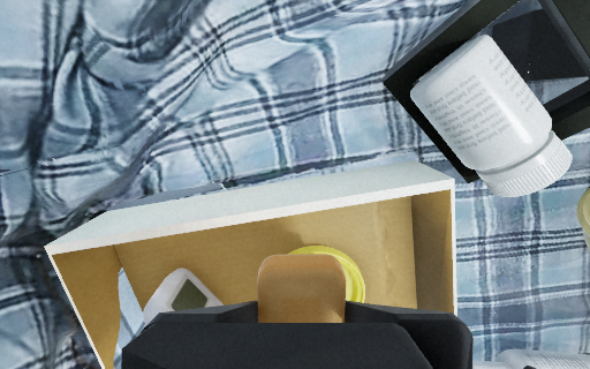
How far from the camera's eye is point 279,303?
0.438ft

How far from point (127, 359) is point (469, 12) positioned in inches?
6.10

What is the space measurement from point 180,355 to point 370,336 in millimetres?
45

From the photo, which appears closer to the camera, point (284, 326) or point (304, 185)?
point (284, 326)

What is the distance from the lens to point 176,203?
0.16 m

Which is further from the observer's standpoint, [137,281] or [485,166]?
[137,281]

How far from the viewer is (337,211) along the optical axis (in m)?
0.17

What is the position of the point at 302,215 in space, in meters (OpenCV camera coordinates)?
(0.004, 0.018, 0.172)

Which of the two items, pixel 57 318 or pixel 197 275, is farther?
pixel 197 275

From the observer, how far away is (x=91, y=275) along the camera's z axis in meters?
0.15

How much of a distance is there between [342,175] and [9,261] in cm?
17.0

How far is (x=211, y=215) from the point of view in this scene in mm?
132

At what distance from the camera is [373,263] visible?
182 millimetres

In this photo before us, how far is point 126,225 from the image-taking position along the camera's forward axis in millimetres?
139

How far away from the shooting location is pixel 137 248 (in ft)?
0.58

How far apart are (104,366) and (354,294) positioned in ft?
0.47

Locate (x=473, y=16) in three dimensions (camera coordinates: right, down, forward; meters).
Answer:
(0.068, -0.064, 0.110)
